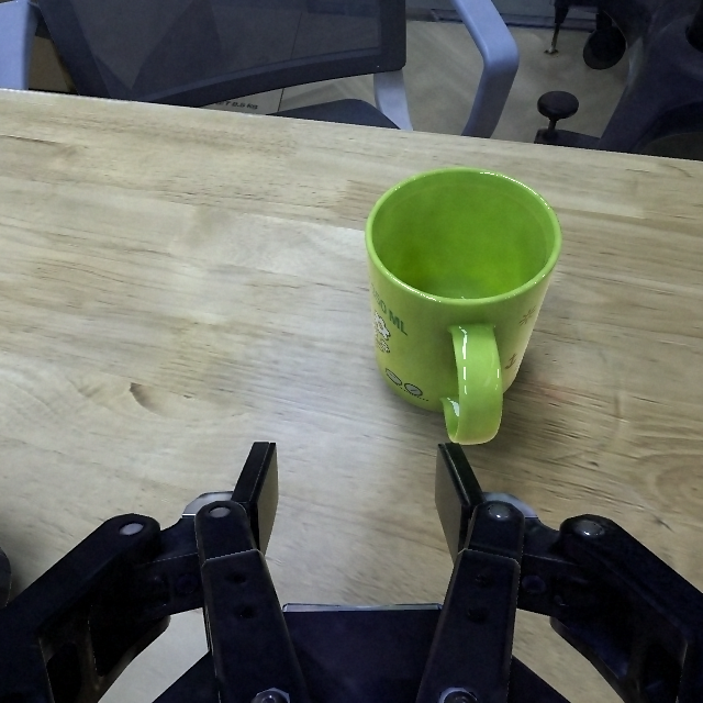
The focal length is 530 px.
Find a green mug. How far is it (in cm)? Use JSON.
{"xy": [439, 272], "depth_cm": 31.0}
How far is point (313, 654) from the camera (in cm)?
8.7
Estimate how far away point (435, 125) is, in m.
1.56
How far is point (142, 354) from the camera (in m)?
0.33
